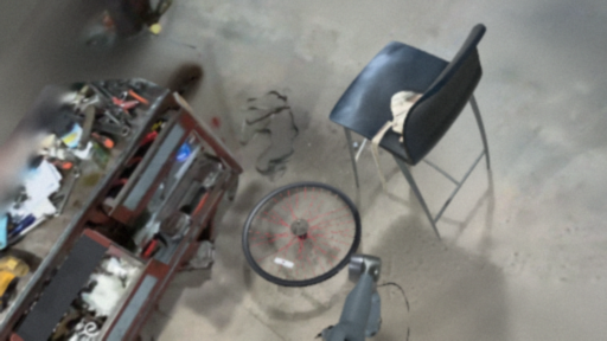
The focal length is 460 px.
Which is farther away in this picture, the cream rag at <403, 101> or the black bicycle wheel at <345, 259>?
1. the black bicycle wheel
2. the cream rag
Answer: 1
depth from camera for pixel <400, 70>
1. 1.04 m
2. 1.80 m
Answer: 2
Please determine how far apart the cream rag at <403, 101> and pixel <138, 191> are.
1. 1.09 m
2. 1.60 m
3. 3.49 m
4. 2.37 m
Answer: 1
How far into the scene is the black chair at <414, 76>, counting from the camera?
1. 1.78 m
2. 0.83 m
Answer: 1
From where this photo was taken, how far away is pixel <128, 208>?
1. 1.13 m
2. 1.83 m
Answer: 2
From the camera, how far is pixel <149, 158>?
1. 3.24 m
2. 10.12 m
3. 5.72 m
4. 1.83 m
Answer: 4
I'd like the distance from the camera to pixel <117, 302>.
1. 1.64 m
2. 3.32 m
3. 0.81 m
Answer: 1
